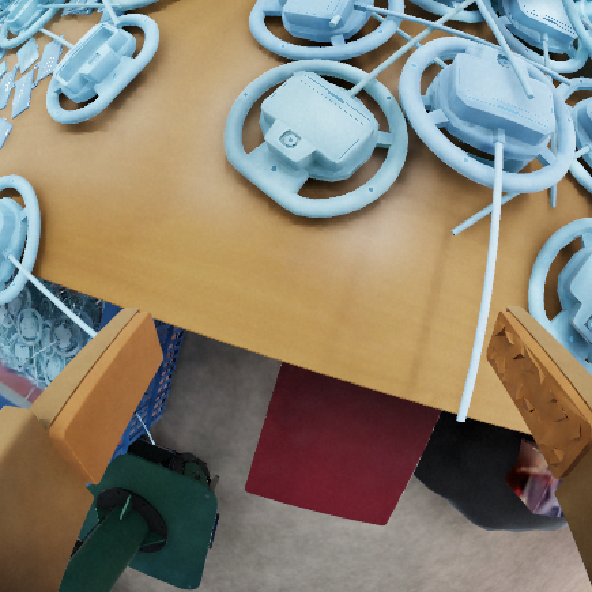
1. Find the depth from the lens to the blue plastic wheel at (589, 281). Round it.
Looks like 0.14 metres.
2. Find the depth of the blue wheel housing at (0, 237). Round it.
Looks like 0.18 metres.
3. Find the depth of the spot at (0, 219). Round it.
Looks like 0.18 metres.
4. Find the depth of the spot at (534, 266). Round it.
Looks like 0.18 metres.
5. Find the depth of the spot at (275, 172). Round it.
Looks like 0.18 metres.
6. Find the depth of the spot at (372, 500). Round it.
Looks like 0.51 metres.
